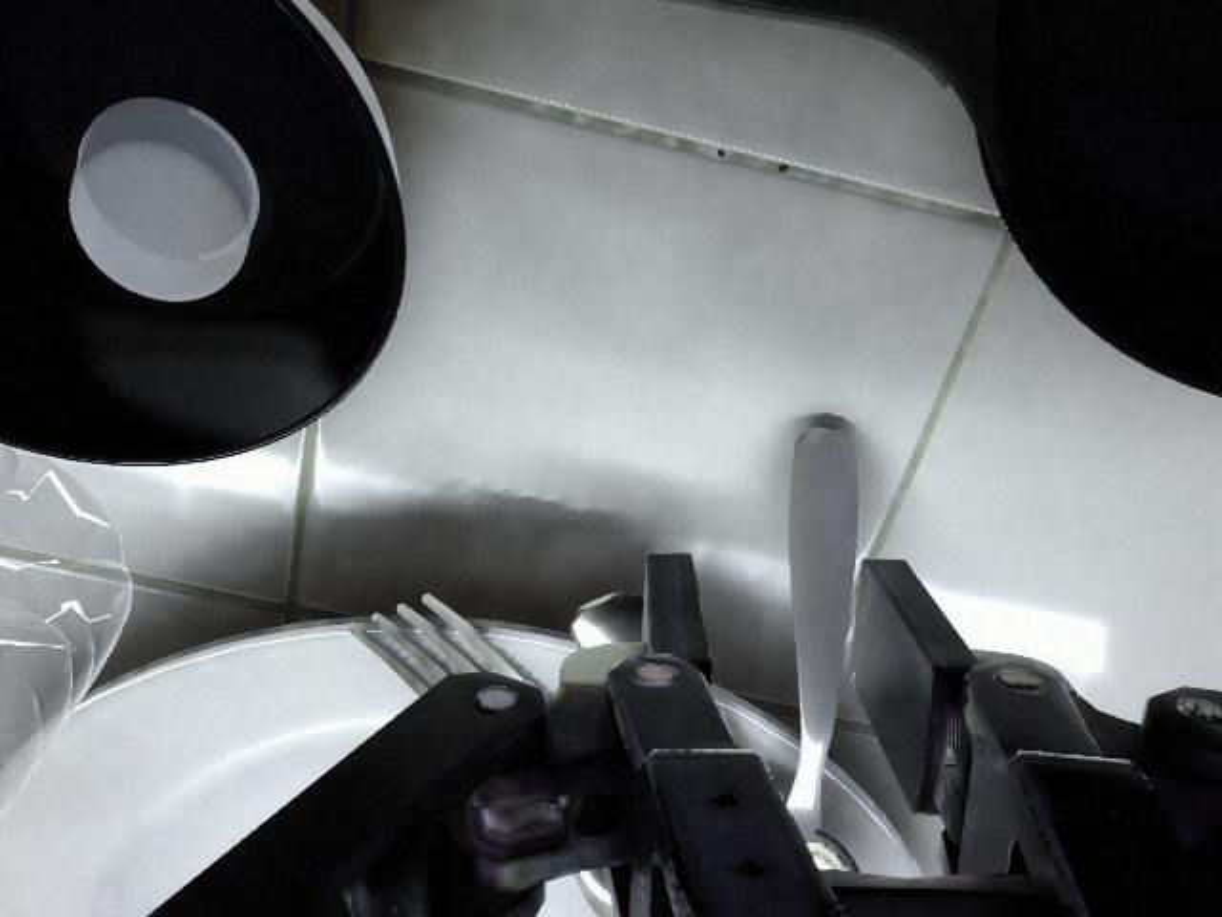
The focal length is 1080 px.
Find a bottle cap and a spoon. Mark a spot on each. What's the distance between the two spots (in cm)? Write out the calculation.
Bottle cap: pixel (146, 190), depth ≈ 17.2 cm
Spoon: pixel (821, 572), depth ≈ 19.5 cm
Gap across the image ≈ 12.9 cm
Depth gap = 19.5 − 17.2 = 2.3 cm
Straight-line distance = √(gap across the image² + depth gap²) = √(12.9² + 2.3²) = 13.1 cm
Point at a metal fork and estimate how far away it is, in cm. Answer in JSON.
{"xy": [505, 667], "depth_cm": 20.0}
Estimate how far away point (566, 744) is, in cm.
12.0
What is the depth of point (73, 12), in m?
0.167
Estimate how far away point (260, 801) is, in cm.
24.3
